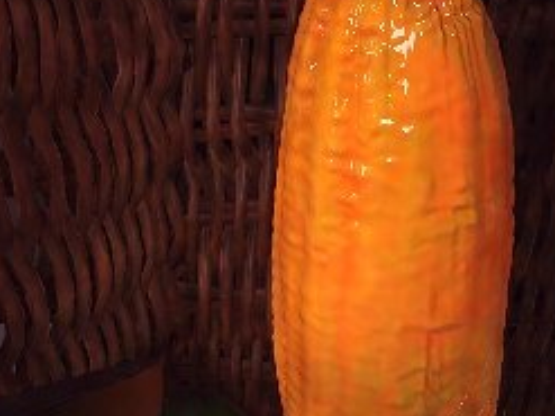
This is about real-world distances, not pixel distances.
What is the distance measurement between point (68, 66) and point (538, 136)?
0.093 m

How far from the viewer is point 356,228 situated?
0.153 meters

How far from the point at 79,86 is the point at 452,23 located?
0.231 ft

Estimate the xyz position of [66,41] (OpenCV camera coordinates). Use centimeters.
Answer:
(-3.6, -2.8, 16.6)

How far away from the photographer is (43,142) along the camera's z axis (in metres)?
0.167

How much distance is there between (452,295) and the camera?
157 millimetres

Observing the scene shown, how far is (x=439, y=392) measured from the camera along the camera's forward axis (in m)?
0.165

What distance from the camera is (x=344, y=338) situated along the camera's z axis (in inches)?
6.41

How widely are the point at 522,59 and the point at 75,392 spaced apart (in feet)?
0.370

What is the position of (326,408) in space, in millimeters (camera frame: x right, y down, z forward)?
(9, 38, 170)

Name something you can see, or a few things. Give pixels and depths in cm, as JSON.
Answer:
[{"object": "yellow vegetable", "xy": [439, 147], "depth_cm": 14.8}]

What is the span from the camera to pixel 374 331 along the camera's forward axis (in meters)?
0.159

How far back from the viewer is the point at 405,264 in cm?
15.3

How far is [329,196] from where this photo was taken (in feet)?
0.506

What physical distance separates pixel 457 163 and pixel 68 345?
0.087 m
